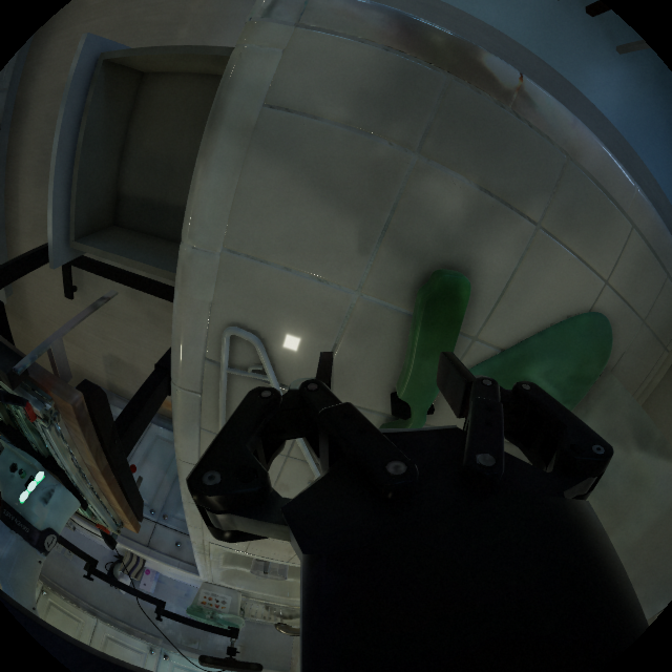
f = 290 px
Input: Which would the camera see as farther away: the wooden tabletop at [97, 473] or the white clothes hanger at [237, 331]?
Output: the wooden tabletop
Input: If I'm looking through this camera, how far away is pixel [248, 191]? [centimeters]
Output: around 18.4 cm
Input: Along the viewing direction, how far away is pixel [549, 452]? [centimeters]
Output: around 9.5 cm
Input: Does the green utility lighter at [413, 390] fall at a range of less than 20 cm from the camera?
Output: no
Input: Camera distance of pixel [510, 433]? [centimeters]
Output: around 11.6 cm
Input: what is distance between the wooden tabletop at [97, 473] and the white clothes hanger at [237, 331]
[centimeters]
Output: around 43.4 cm
